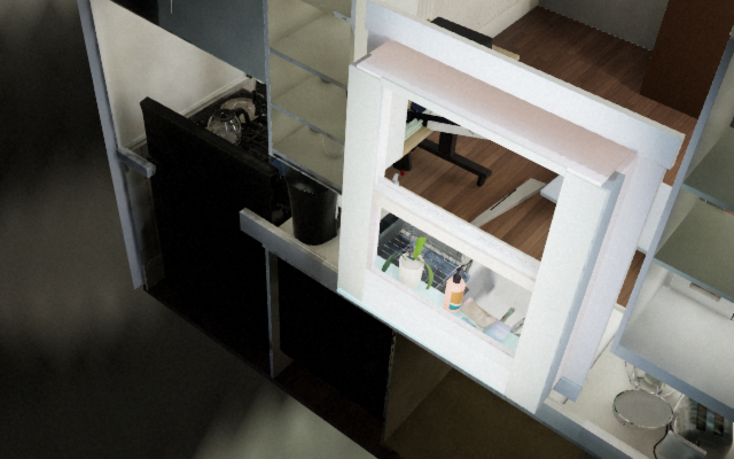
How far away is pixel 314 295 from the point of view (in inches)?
139.71

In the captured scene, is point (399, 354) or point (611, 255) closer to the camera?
point (611, 255)

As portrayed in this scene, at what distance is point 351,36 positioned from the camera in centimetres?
259.9

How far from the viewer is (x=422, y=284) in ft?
9.964

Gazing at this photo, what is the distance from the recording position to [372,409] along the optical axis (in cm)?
374.5

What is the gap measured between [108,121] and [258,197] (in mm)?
817

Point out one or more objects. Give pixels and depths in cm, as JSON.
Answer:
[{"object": "pink soap bottle", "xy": [458, 287], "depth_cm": 286.7}, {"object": "potted plant", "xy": [411, 267], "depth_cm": 295.7}, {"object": "round grey disc", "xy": [656, 411], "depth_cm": 298.8}, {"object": "stove grate", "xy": [239, 93], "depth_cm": 419.9}]

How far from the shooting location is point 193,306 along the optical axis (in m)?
4.441

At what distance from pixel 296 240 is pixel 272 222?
0.215 m

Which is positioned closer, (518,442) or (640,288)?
(640,288)

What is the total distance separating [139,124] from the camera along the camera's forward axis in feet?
12.804

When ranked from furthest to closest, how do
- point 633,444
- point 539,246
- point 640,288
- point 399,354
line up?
1. point 539,246
2. point 399,354
3. point 633,444
4. point 640,288

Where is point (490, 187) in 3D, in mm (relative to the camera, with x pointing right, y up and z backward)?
(744, 252, -5239)

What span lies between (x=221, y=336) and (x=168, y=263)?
45.8 centimetres

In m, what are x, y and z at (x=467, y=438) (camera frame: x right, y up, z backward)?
(0.442, -0.922, -3.827)

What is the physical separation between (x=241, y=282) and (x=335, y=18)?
1.461m

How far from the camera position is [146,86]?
3826mm

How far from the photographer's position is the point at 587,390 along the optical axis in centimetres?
306.3
